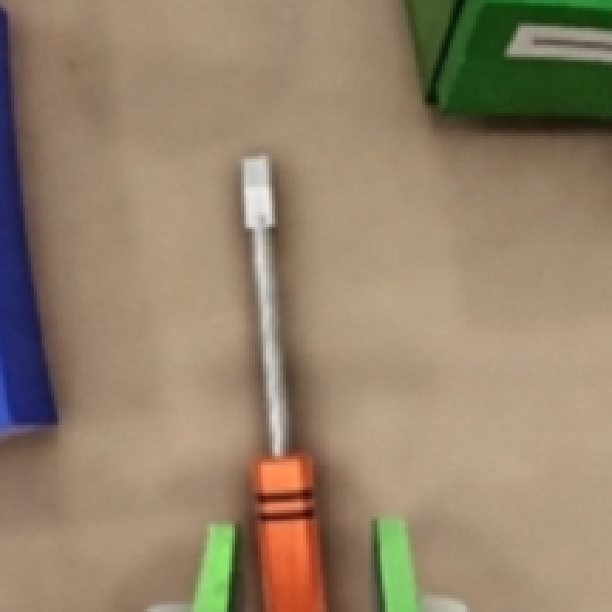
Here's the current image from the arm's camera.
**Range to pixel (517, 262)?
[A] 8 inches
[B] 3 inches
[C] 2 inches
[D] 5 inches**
A

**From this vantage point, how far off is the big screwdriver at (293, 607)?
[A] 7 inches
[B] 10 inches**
A

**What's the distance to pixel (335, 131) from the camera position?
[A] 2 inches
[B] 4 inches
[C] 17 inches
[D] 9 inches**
D

